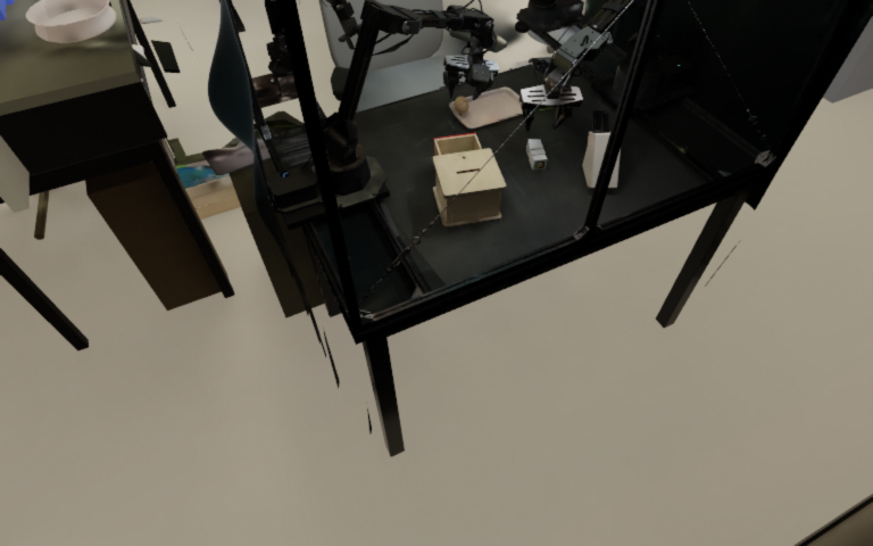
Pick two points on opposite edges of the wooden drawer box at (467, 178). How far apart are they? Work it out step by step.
True size ≈ 16.8 cm
Endpoints: (436, 183), (502, 174)
Size in pixels = √((502 - 436)² + (183 - 174)²) = 67 px
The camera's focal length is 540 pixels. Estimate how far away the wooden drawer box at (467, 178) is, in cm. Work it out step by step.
Distance from the camera = focal length × true size / size in pixels = 540 × 16.8 / 67 = 135.4 cm
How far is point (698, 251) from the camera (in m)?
1.75
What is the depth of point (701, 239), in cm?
171.8
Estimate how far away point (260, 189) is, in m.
1.46
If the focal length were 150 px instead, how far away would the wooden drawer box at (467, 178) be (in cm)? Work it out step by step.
Distance from the camera = focal length × true size / size in pixels = 150 × 16.8 / 67 = 37.6 cm
